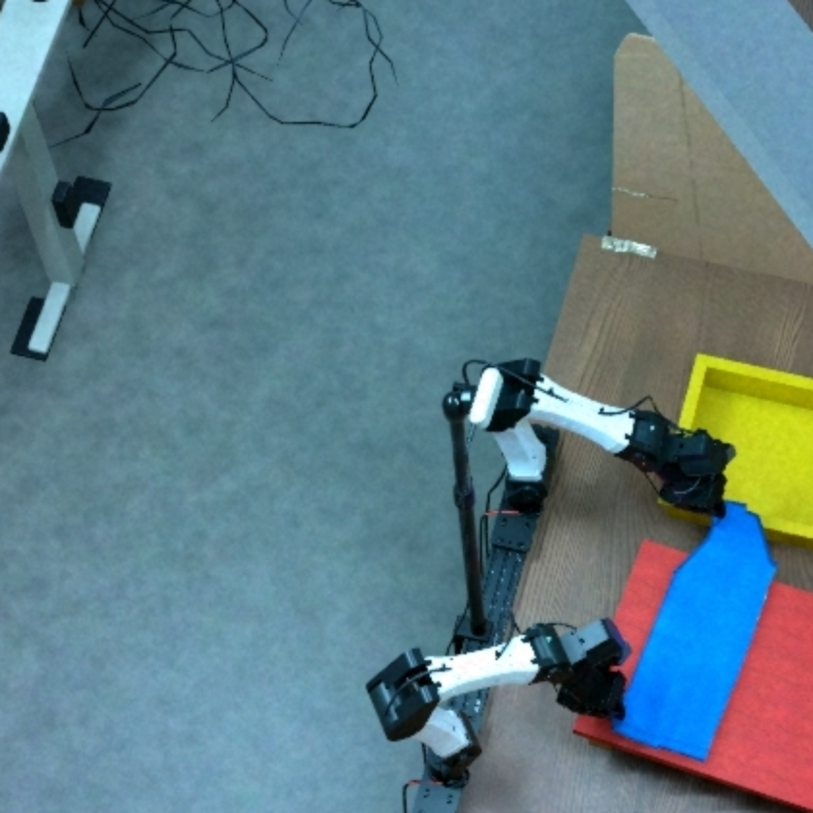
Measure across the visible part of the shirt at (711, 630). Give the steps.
Actual size: about 16.1 cm
Opposite edges: (658, 609), (748, 645)
Apparent size = sqrt((748 - 658)^2 + (645 - 609)^2) = 97 px
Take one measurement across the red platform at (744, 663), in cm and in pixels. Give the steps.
Actual size: about 36.1 cm
Opposite edges: (706, 777), (772, 580)
Apparent size = sqrt((772 - 706)^2 + (777 - 580)^2) = 208 px
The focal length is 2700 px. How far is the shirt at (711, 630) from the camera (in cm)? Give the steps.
Depth = focal length * actual size / apparent size = 2700 * 16.1 / 97 = 448.1 cm
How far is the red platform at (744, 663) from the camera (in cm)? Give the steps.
Depth = focal length * actual size / apparent size = 2700 * 36.1 / 208 = 468.6 cm
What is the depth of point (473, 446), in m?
5.59
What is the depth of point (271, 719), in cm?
531.8
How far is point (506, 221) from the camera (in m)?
5.83
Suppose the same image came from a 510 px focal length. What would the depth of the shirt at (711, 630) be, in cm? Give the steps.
Depth = focal length * actual size / apparent size = 510 * 16.1 / 97 = 84.6 cm
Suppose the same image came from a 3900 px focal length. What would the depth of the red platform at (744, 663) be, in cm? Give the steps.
Depth = focal length * actual size / apparent size = 3900 * 36.1 / 208 = 676.9 cm
